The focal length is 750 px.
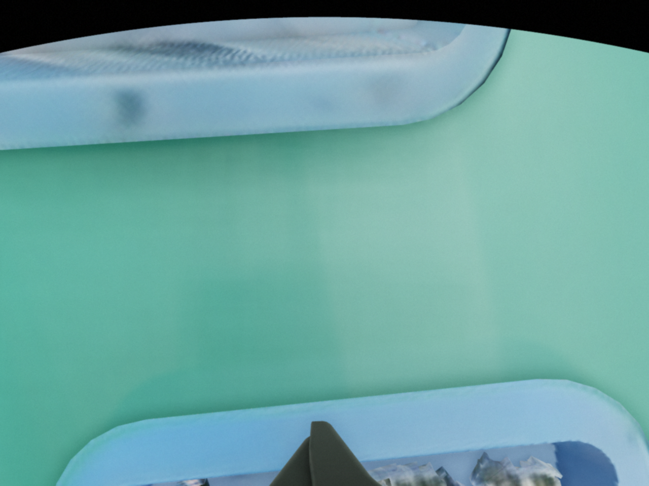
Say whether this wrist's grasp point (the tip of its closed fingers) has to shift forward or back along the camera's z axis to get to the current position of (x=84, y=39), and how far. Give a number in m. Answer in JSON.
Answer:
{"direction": "forward", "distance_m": 0.020}

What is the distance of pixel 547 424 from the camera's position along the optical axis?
0.465 feet

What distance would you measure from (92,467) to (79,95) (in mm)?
70

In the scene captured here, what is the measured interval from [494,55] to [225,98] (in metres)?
0.049

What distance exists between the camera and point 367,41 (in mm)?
143

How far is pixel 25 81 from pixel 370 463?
10.3 cm

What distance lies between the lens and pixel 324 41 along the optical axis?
14.5 centimetres

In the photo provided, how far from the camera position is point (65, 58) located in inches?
5.71

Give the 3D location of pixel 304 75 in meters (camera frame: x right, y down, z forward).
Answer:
(-0.004, -0.030, 0.134)

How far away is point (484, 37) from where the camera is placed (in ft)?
0.439

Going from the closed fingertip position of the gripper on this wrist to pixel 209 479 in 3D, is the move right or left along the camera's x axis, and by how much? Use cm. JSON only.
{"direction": "left", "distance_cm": 2.4}

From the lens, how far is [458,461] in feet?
0.526

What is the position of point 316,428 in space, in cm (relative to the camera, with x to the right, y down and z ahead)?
(-0.1, 3.0, 12.0)

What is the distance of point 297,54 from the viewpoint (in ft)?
0.452

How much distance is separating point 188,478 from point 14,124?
74 mm

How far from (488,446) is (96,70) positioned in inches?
3.99

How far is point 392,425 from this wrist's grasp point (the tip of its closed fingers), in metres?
0.018

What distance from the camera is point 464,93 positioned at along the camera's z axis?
0.444 feet

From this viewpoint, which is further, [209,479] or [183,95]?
[209,479]

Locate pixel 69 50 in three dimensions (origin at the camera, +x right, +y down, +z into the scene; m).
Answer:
(-0.052, -0.039, 0.151)

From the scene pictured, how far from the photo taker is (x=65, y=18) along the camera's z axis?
1.7cm

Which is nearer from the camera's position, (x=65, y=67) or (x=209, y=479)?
(x=65, y=67)

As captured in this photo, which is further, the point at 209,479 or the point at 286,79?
the point at 209,479

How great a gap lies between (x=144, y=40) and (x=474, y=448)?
0.339ft

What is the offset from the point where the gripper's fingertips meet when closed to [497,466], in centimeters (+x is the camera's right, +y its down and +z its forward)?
(3.7, 0.9, 2.6)
